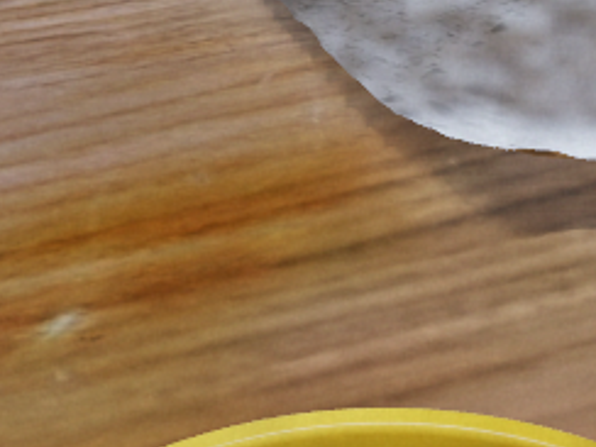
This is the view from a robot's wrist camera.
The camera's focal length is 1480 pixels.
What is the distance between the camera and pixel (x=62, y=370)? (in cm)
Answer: approximately 20 cm
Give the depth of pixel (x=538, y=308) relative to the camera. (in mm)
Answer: approximately 202 mm
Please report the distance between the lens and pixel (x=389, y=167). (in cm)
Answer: approximately 23 cm
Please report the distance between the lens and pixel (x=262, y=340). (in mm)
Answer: approximately 199 mm
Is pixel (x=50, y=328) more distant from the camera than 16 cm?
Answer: yes
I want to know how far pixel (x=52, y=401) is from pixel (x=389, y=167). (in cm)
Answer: approximately 7 cm
